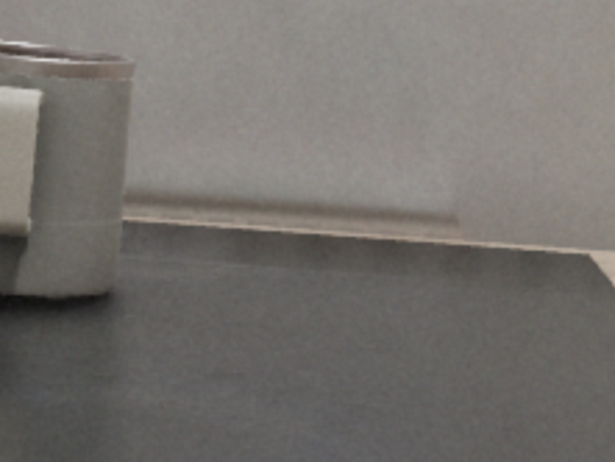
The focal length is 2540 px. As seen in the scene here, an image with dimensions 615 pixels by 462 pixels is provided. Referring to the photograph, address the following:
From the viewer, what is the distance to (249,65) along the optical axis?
1281 millimetres

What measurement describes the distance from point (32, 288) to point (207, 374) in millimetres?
126

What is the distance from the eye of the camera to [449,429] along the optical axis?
889mm

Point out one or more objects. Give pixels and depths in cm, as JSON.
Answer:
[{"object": "grey cup", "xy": [48, 173], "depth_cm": 103.8}]

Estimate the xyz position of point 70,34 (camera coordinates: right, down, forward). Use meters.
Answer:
(-0.118, -0.098, 1.275)

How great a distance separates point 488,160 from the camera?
129.3 cm

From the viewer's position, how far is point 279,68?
4.205ft

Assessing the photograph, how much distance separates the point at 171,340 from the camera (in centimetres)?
100.0

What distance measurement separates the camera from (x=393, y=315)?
108.6 cm

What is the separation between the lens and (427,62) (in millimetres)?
1284

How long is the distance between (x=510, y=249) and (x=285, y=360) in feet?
1.062

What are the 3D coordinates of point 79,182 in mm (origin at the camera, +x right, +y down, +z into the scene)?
(-94, -20, 1046)

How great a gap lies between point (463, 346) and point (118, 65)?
0.184 metres

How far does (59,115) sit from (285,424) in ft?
0.707

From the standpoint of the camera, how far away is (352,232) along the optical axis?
129.7 centimetres
